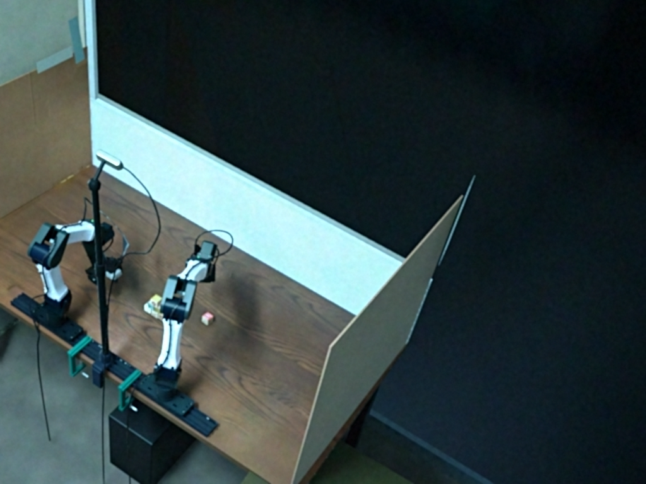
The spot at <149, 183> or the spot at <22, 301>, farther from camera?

The spot at <149, 183>.

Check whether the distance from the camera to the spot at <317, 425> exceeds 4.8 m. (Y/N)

N.

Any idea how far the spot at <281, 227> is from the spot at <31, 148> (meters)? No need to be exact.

Approximately 1.1 m.

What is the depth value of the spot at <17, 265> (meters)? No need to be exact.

Approximately 3.0 m.

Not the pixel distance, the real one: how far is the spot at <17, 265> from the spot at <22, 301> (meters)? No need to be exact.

Approximately 0.2 m.

